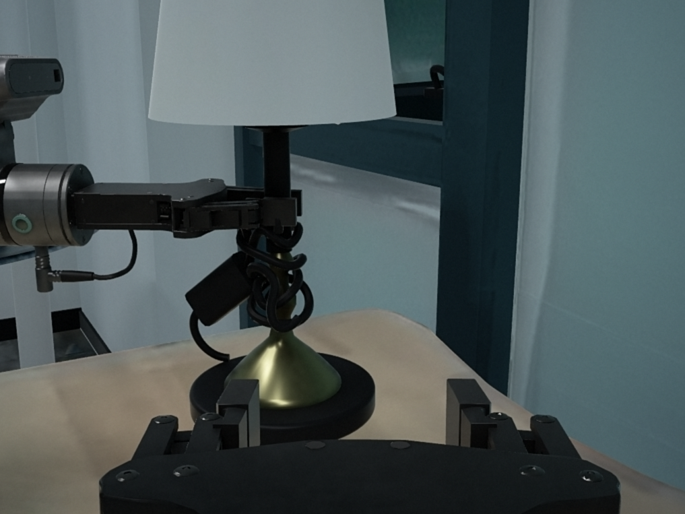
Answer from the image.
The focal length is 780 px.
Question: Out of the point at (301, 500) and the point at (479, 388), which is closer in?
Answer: point at (301, 500)

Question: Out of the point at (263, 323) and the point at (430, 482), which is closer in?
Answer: point at (430, 482)

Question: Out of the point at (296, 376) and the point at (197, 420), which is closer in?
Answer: point at (197, 420)

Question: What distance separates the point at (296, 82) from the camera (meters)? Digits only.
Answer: 0.433

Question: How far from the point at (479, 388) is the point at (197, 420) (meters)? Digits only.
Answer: 0.069

